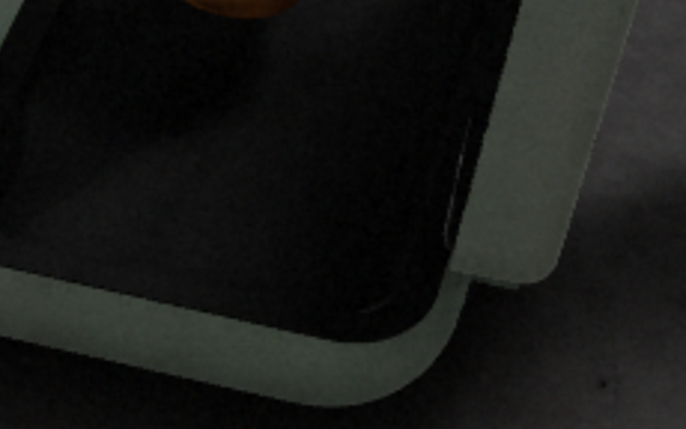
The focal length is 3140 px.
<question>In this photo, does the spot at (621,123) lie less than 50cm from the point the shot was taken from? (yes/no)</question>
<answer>No</answer>
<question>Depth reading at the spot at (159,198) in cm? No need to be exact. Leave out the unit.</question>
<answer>105</answer>
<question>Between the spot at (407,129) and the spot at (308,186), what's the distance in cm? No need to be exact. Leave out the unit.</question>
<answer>5</answer>
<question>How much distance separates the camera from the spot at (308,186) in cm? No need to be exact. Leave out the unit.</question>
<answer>106</answer>
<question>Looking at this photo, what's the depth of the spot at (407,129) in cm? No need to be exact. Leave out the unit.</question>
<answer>108</answer>
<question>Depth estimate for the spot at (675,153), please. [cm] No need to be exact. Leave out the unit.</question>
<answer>116</answer>
